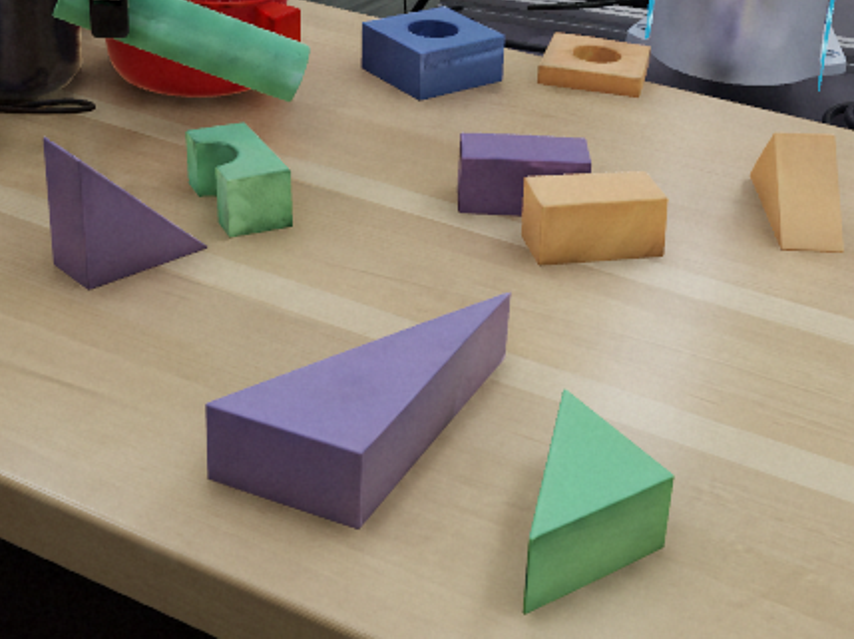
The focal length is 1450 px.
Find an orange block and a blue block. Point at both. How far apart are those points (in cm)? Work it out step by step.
Orange block: pixel (598, 64), depth ~ 106.9 cm
Blue block: pixel (460, 62), depth ~ 103.7 cm
Gap in the image plane ~ 10.0 cm
Depth gap = 106.9 - 103.7 = 3.2 cm
Straight-line distance = sqrt(gap in the image plane**2 + depth gap**2) = sqrt(10.0**2 + 3.2**2) = 10.5 cm
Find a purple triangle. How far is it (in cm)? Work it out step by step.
Position in the image: (335, 425)
Opposite edges: (346, 350), (396, 485)
Span in the image = sqrt((396 - 346)**2 + (485 - 350)**2) = 144 px
Real span ~ 6.5 cm
Distance from the camera = focal length * real span / span in the image = 1450 * 6.5 / 144 = 65.5 cm
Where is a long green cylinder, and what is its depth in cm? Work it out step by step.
Position in the image: (255, 46)
Opposite edges: (129, 11), (302, 76)
Span in the image = sqrt((302 - 129)**2 + (76 - 11)**2) = 185 px
Real span ~ 11.0 cm
Distance from the camera = focal length * real span / span in the image = 1450 * 11.0 / 185 = 86.2 cm
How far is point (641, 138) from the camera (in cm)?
99.0
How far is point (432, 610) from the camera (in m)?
0.561
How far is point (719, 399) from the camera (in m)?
0.706
